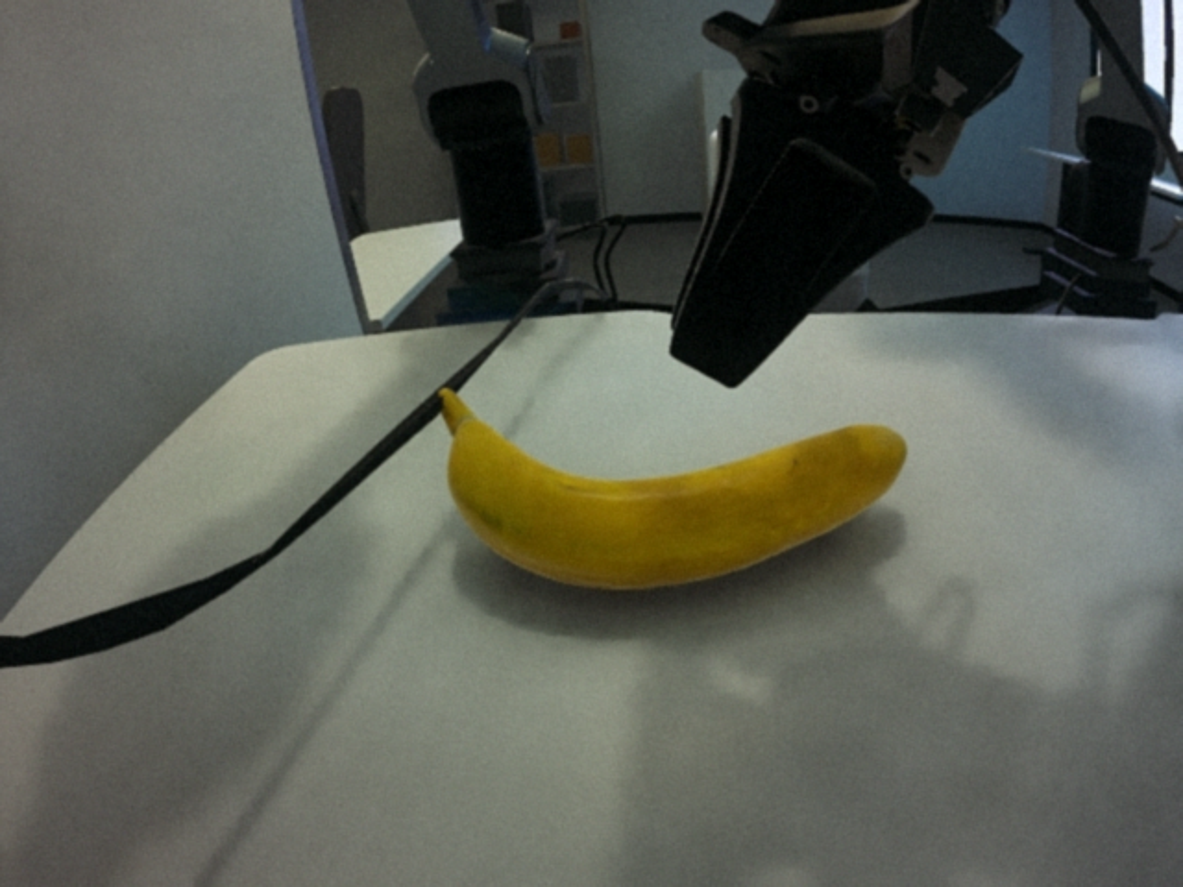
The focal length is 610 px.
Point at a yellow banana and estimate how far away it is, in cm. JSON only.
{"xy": [488, 490], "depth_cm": 21.0}
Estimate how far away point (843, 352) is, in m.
0.37
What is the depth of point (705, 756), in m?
0.16
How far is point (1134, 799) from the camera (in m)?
0.11
